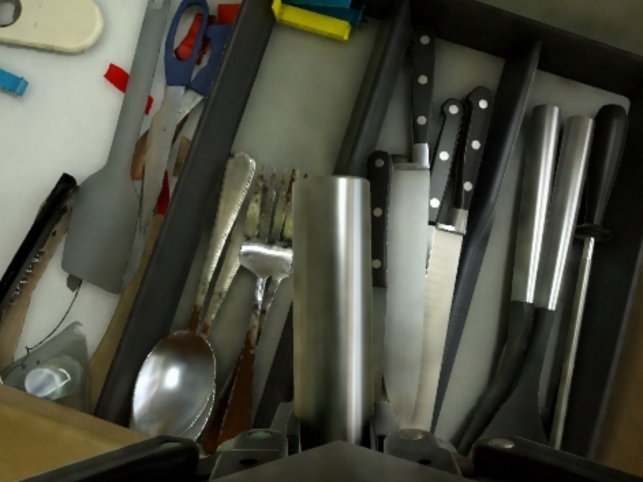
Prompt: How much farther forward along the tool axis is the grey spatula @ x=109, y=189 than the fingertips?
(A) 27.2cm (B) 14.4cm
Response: (A) 27.2cm

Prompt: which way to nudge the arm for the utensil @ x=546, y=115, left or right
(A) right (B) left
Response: (A) right

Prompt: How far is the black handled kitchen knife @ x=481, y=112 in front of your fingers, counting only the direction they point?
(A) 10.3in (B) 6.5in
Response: (A) 10.3in

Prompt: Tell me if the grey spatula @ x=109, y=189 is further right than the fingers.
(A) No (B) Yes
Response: (A) No

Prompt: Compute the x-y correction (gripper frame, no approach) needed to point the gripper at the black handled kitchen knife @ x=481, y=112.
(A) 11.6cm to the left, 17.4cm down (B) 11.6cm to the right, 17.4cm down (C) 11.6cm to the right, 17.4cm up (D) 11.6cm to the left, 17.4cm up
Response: (C) 11.6cm to the right, 17.4cm up

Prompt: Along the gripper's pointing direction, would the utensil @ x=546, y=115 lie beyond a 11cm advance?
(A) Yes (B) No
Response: (A) Yes

